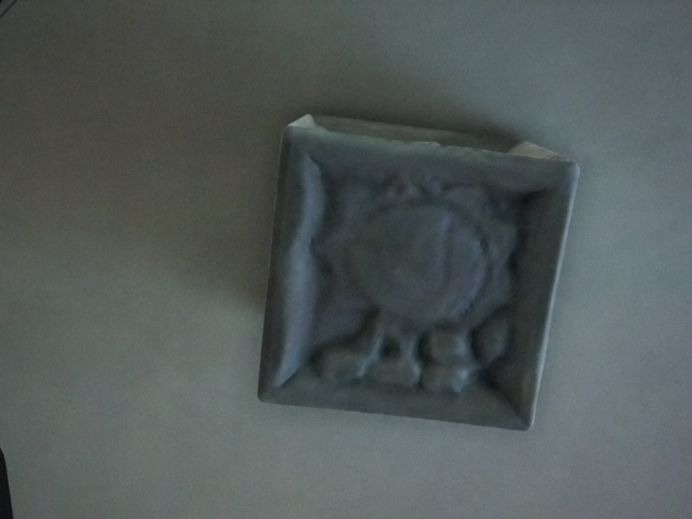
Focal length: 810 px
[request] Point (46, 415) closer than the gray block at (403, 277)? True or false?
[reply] false
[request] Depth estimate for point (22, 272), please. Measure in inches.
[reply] 8.3
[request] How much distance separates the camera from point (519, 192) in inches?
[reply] 5.9
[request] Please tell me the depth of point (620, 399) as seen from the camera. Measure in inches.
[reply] 8.4
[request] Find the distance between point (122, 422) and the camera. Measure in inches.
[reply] 8.6
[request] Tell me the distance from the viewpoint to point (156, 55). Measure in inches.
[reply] 7.8
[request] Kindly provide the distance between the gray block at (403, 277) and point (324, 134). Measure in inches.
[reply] 1.2
